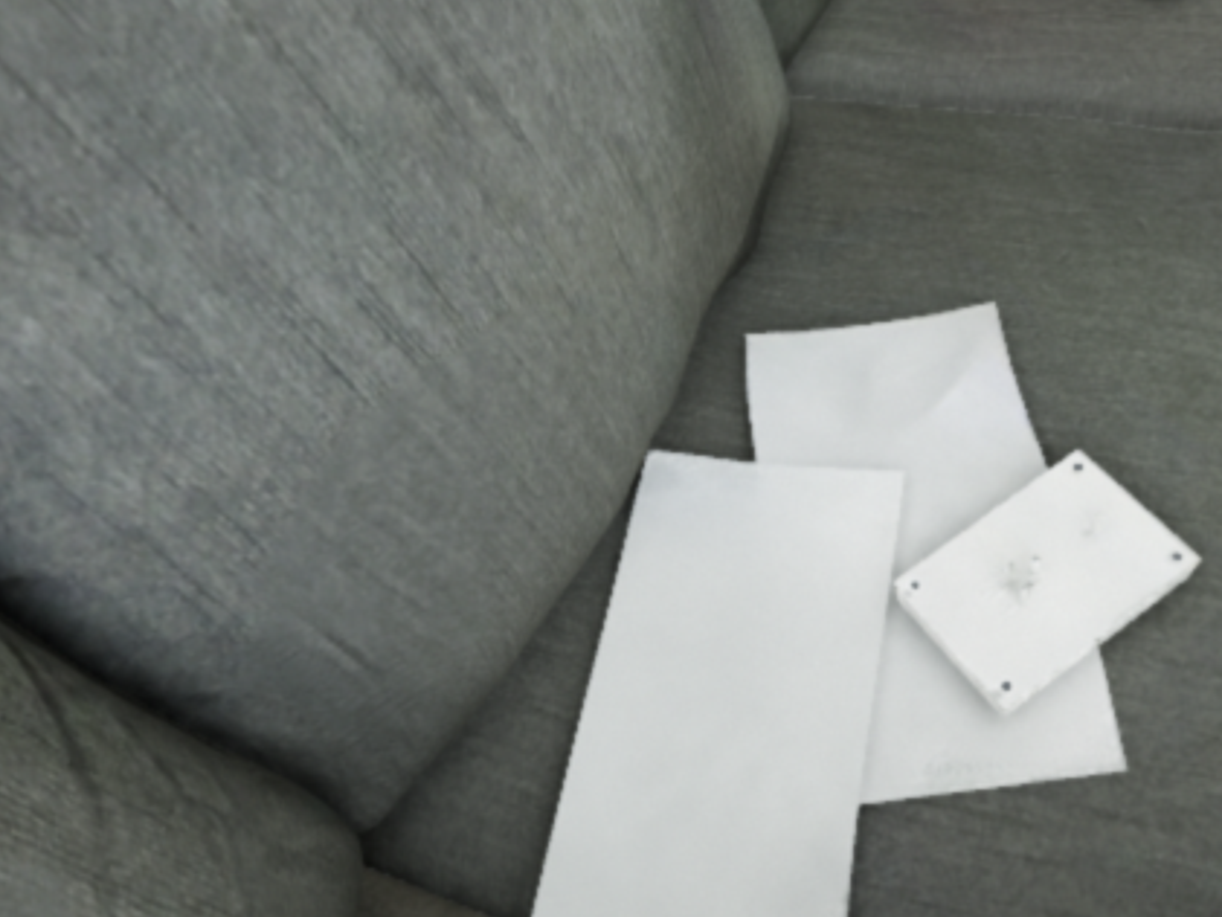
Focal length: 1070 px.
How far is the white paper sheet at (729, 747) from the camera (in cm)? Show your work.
Actual size ≈ 13.8 cm
Opposite edges: (577, 731), (864, 762)
Size in the image = sqrt((864 - 577)^2 + (762 - 731)^2) = 289 px
Distance from the camera = focal length * actual size / size in the image = 1070 * 13.8 / 289 = 51.1 cm
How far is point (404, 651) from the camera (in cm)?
45.3
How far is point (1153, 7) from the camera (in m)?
0.777
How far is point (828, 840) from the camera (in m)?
0.478
